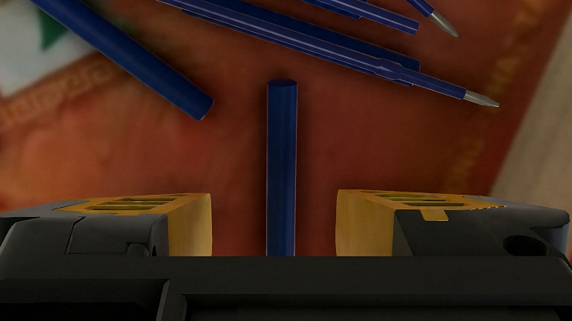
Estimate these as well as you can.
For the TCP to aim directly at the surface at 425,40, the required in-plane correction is 3.4 cm right and 3.9 cm up.
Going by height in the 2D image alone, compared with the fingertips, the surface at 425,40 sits higher.
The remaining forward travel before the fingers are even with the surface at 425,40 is 1.4 cm.
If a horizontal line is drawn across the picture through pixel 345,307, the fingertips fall above it.
